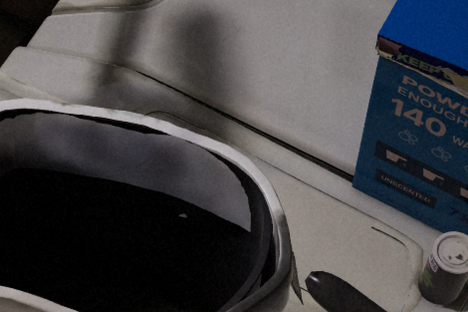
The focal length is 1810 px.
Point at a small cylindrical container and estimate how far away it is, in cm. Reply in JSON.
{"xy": [439, 283], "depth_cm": 171.5}
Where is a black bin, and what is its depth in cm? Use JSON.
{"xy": [104, 277], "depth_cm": 167.4}
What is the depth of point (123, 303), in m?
1.668
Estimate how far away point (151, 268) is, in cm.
164.4
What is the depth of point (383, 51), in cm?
158.8
